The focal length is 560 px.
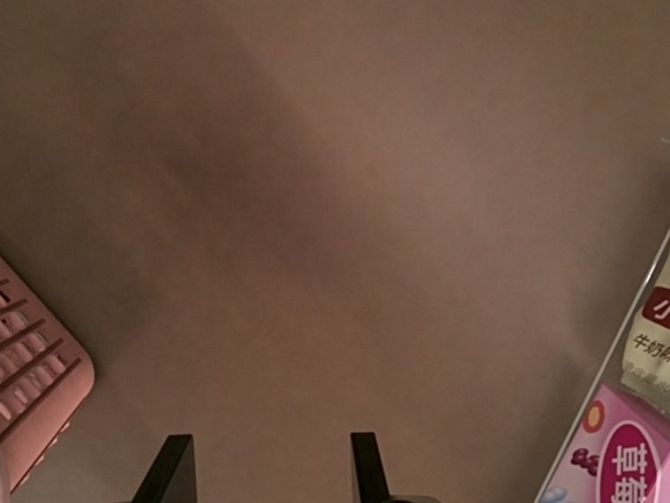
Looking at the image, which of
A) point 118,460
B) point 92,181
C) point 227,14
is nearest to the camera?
point 227,14

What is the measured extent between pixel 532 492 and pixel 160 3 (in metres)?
0.476

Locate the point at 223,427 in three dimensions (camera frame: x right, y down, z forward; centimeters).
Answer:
(-9.3, 14.6, 46.7)

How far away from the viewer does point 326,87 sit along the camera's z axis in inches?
16.23

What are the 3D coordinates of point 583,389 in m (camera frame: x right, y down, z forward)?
(0.190, 0.105, 0.447)

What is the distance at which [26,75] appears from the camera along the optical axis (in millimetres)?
419

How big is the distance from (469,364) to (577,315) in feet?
0.290

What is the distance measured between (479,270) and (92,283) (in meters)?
0.308

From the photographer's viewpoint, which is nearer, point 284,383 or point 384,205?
point 384,205

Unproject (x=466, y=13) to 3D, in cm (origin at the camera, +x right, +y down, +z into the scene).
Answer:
(9.2, -16.8, 39.9)

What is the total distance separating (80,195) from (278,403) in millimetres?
231

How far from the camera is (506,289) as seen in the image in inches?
17.12

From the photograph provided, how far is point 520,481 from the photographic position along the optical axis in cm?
46.4

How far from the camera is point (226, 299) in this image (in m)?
0.446

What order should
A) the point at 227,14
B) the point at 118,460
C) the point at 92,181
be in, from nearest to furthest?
the point at 227,14
the point at 92,181
the point at 118,460

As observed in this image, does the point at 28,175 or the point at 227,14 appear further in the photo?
the point at 28,175

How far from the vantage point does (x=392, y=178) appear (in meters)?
0.423

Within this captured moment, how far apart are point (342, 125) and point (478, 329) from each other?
0.187 meters

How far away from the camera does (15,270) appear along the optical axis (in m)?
0.450

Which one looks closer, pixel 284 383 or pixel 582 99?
pixel 582 99

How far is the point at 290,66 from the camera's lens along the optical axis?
0.410 meters

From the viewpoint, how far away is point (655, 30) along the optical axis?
39.6cm

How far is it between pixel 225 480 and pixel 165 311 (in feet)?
0.503
